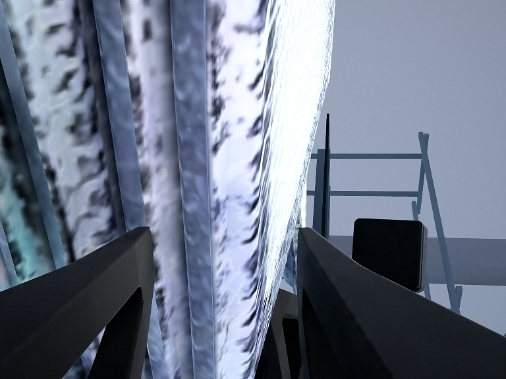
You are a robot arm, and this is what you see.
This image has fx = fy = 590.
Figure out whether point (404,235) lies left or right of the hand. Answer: right
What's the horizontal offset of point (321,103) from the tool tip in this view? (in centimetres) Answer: right: 4.6 cm
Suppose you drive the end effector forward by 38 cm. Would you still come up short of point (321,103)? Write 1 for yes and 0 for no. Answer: 0
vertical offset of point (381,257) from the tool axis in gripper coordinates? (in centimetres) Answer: down: 12.8 cm
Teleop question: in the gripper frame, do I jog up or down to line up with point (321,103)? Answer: down
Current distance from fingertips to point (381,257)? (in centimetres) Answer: 23.2 cm
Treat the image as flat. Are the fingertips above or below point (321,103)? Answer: below
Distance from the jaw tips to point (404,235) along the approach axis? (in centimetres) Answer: 17.9 cm
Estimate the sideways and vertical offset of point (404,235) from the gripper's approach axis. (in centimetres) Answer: right: 9.5 cm, then down: 11.5 cm
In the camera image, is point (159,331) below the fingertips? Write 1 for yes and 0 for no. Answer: 1
